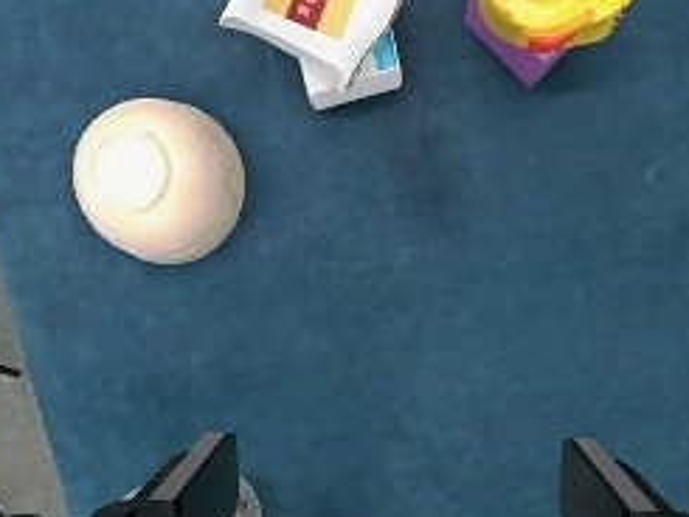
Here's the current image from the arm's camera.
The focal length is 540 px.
What's the depth to the spot at x=37, y=175? Report lengths in millimetres. Just the number.
428

depth from camera for the spot at x=659, y=74
Report lengths in millimetres. Just the number.
377

Estimate the distance between the camera and the spot at x=223, y=167. Report lengths in millimetres. Just the number.
382

